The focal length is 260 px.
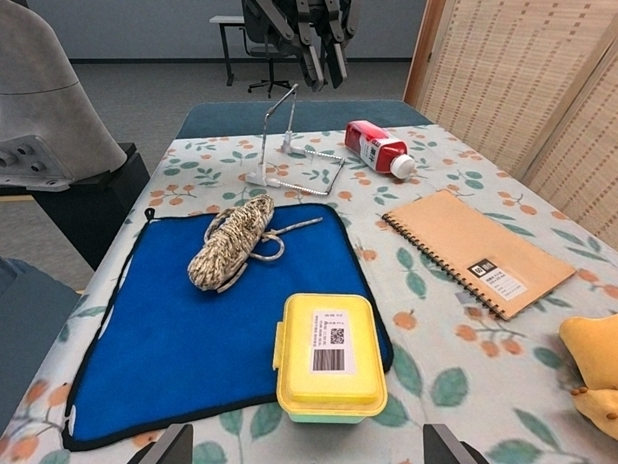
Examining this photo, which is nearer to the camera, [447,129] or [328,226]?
[328,226]

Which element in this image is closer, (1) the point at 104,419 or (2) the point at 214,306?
(1) the point at 104,419

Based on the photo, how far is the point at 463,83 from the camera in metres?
0.904

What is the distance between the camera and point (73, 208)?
0.495 meters

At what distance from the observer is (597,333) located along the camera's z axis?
0.231 m

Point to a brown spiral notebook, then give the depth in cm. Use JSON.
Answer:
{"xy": [482, 241], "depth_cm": 37.5}

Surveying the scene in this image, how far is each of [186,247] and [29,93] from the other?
1.088ft

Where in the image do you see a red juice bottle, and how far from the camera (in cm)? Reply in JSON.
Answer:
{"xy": [365, 136], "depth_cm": 52.8}

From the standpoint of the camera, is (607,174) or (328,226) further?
(607,174)

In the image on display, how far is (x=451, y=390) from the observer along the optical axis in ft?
0.778

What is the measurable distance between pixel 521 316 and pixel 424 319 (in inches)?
4.41

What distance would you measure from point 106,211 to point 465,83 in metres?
1.119

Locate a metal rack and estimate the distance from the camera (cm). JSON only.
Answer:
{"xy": [249, 177], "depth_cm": 48.2}

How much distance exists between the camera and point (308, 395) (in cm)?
16.6

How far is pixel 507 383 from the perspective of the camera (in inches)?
9.56

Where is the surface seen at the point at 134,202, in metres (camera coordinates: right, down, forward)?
(-0.366, -0.061, 0.545)

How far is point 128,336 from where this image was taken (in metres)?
0.266

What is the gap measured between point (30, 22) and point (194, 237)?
36.5 centimetres

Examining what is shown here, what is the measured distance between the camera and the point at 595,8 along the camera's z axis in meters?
0.621

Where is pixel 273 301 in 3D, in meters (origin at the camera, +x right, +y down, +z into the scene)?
(-0.041, 0.080, 0.300)

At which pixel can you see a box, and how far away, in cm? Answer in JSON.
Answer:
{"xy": [310, 348], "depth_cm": 18.7}
